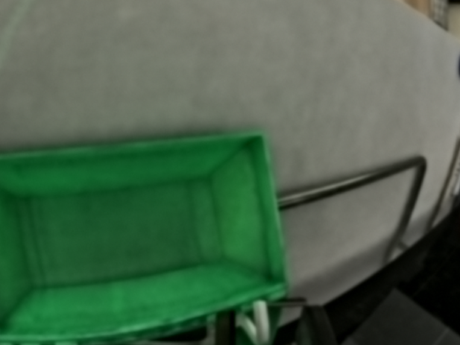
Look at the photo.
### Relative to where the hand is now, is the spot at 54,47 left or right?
In the photo, the spot at 54,47 is found to the left of the gripper.

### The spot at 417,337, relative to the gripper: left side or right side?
To center on the spot at 417,337, the arm must translate right.

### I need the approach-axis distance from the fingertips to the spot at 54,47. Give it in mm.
The approach depth from the fingertips to the spot at 54,47 is about 44 millimetres.

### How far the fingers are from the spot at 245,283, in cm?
From the fingertips, the distance to the spot at 245,283 comes to 4.0 centimetres.

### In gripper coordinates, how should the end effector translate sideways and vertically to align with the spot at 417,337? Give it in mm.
To center the spot at 417,337 on the tool axis, the gripper moves 139 millimetres to the right and 108 millimetres down.

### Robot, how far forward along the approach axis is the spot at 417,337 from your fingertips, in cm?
In the gripper's forward direction, the gap from the tips to the spot at 417,337 measures 3.6 centimetres.

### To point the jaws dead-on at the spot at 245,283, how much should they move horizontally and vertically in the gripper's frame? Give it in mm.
To line the gripper up with the spot at 245,283 in its own frame, it should move 5 millimetres to the left and 14 millimetres down.

